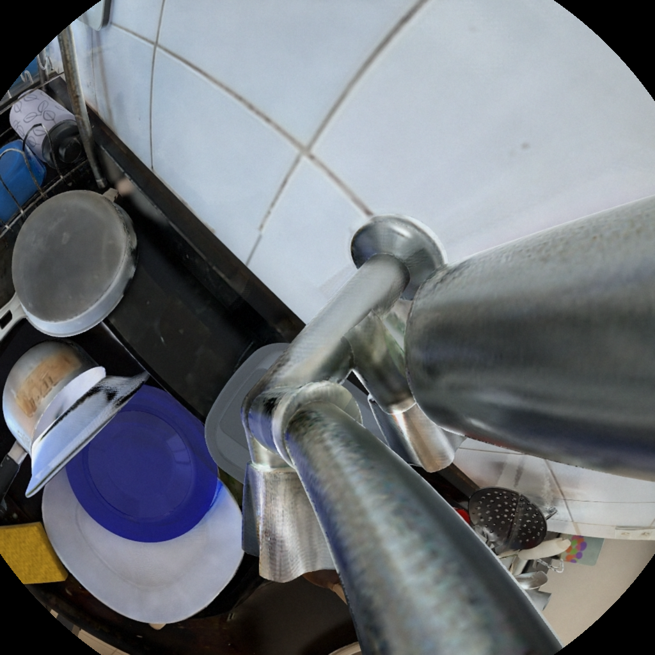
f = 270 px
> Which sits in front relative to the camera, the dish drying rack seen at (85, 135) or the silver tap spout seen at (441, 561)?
The silver tap spout.
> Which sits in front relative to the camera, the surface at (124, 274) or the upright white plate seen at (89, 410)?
The upright white plate seen at (89, 410).
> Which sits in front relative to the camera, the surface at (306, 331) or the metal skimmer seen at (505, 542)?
The surface at (306, 331).
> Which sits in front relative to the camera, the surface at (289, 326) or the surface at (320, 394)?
The surface at (320, 394).
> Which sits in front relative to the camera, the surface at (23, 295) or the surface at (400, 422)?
The surface at (400, 422).
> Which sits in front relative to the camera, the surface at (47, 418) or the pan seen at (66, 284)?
The pan seen at (66, 284).
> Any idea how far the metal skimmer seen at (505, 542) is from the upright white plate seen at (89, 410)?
45.5 cm.
